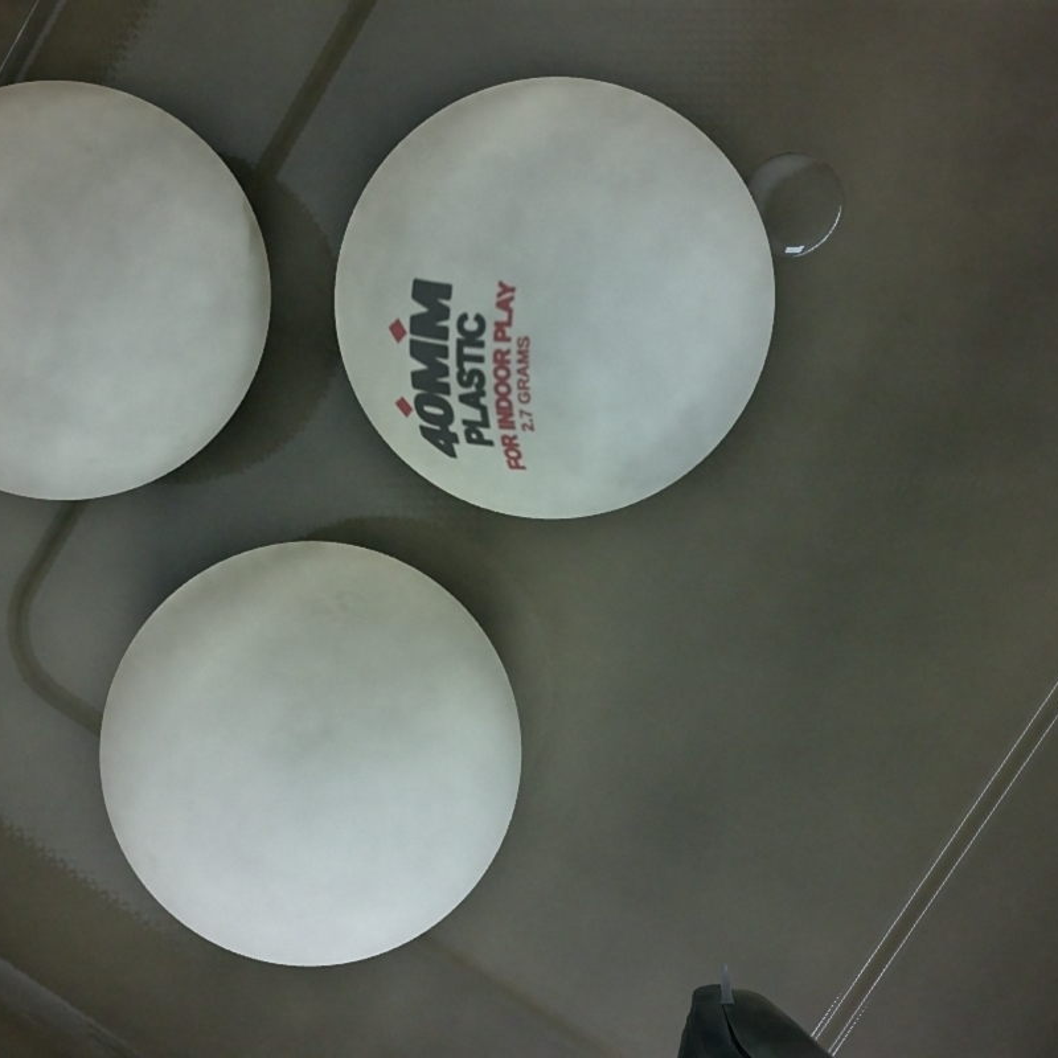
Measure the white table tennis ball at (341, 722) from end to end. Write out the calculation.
Physical size ≈ 3.8 cm
Edges: (161, 903), (460, 604)
Size in pixels = √((460 − 161)² + (903 − 604)²) = 423 px
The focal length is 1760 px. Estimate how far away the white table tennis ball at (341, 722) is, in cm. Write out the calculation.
Depth = focal length × physical size ÷ size in pixels = 1760 × 3.8 ÷ 423 = 15.8 cm
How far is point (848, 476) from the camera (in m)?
0.180
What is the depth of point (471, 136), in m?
0.149
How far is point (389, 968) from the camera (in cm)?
19.3
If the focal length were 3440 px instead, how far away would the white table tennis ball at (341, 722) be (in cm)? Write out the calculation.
Depth = focal length × physical size ÷ size in pixels = 3440 × 3.8 ÷ 423 = 30.9 cm
